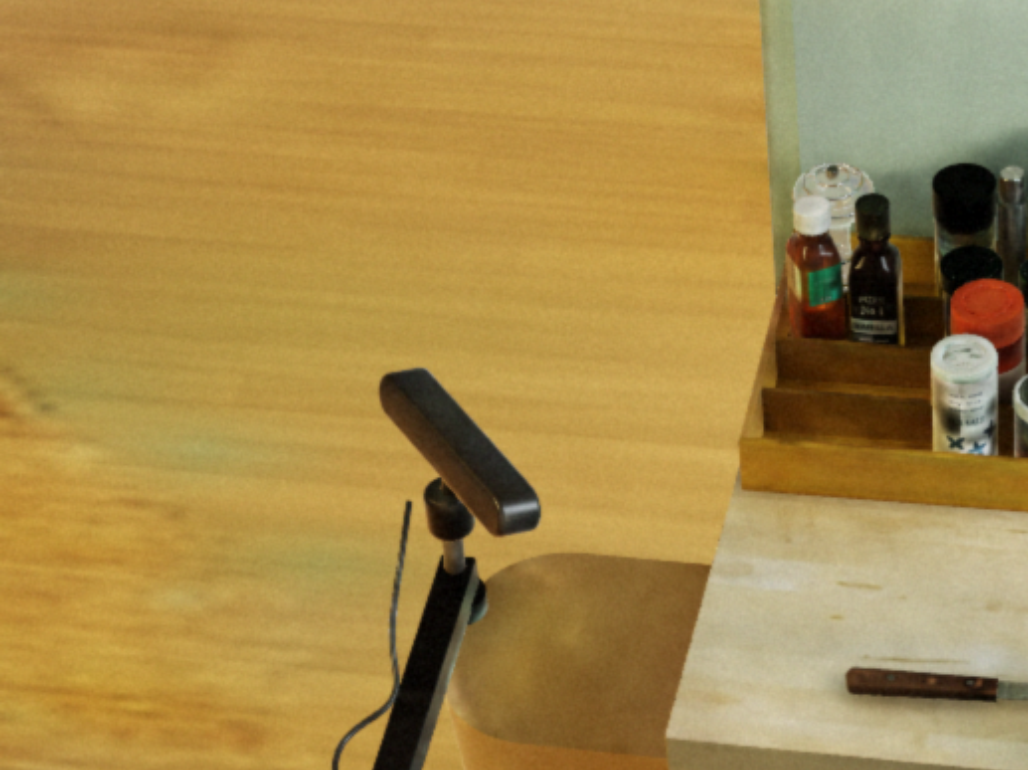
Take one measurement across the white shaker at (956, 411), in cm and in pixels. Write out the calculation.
Real size ≈ 4.8 cm
Endpoints: (933, 411), (997, 411)
Size in the image = 997 - 933 = 64 px
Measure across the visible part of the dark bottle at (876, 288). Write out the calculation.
Real size ≈ 4.3 cm
Endpoints: (847, 290), (902, 288)
Size in the image = √((902 - 847)² + (290 - 288)²) = 55 px
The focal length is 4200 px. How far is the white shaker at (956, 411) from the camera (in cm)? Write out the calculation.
Distance from the camera = focal length · real size / size in the image = 4200 · 4.8 / 64 = 315.0 cm
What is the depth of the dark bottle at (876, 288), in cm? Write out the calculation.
Distance from the camera = focal length · real size / size in the image = 4200 · 4.3 / 55 = 328.4 cm
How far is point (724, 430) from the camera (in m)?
4.642
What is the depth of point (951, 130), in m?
3.288
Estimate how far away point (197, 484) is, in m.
4.631
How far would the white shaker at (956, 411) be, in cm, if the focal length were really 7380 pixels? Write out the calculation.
Distance from the camera = focal length · real size / size in the image = 7380 · 4.8 / 64 = 553.5 cm
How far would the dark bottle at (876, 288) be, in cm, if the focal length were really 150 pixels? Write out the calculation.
Distance from the camera = focal length · real size / size in the image = 150 · 4.3 / 55 = 11.7 cm
